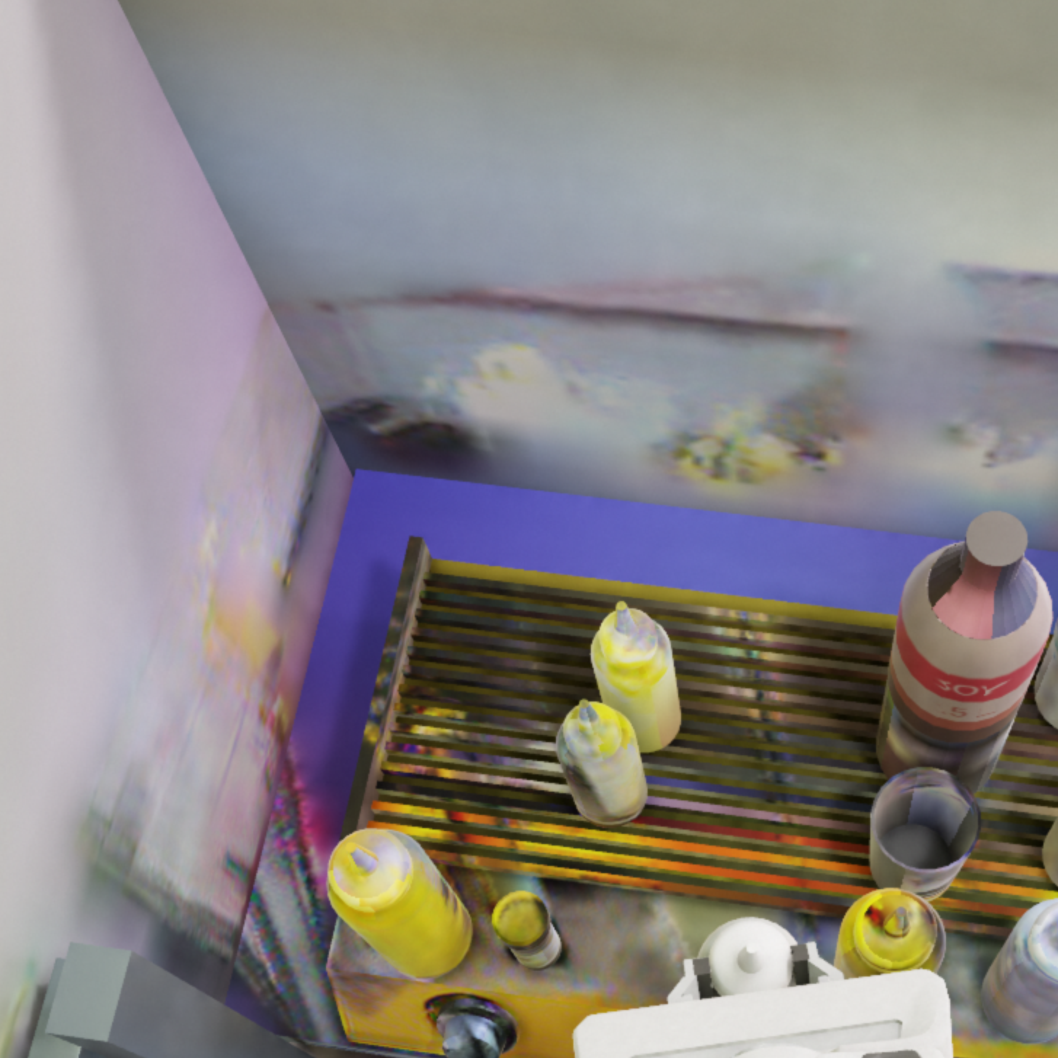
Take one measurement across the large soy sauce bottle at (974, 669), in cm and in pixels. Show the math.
Real span ~ 8.5 cm
Opposite edges: (890, 654), (1030, 679)
Span in pixels = sqrt((1030 - 890)**2 + (679 - 654)**2) = 142 px
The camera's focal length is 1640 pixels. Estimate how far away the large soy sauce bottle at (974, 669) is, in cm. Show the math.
Distance from the camera = focal length * real span / span in pixels = 1640 * 8.5 / 142 = 98.2 cm
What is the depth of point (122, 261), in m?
0.951
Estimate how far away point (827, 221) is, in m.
0.997
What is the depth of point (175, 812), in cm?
112.8
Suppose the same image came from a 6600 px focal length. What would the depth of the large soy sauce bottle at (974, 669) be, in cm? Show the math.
Distance from the camera = focal length * real span / span in pixels = 6600 * 8.5 / 142 = 395.1 cm
